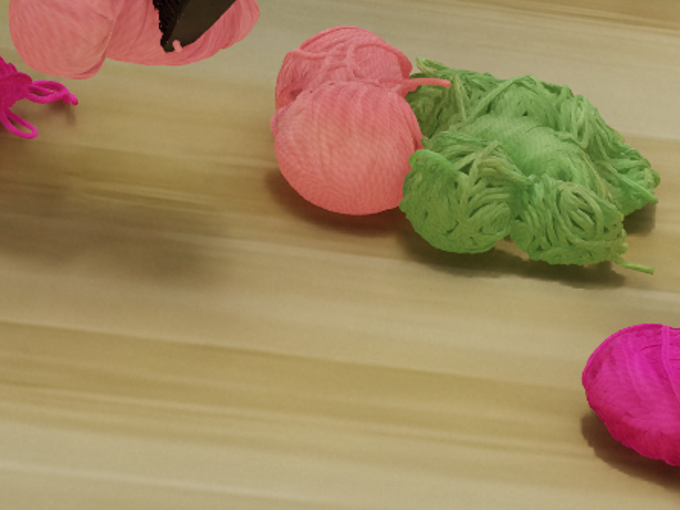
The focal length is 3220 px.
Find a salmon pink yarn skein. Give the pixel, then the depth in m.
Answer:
(347, 164), 1.078 m

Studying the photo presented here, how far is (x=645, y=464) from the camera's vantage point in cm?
97.8

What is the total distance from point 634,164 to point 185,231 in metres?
0.17

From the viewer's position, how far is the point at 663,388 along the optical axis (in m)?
0.96

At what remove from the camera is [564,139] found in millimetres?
1115

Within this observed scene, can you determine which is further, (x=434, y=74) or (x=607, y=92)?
(x=607, y=92)

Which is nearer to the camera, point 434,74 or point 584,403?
point 584,403

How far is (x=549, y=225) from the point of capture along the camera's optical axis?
1076 millimetres

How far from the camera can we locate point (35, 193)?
107.0cm

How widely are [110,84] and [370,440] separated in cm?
25.6

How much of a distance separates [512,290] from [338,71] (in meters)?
0.11

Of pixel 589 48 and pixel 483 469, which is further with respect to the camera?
pixel 589 48

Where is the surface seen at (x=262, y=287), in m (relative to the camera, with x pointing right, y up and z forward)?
(-0.025, -0.011, 1.038)

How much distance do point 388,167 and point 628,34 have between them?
0.887 ft

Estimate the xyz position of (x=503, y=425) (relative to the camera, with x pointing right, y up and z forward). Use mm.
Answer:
(50, -52, 984)

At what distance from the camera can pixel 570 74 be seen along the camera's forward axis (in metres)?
1.27

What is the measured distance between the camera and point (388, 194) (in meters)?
1.08

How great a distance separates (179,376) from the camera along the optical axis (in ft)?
3.19
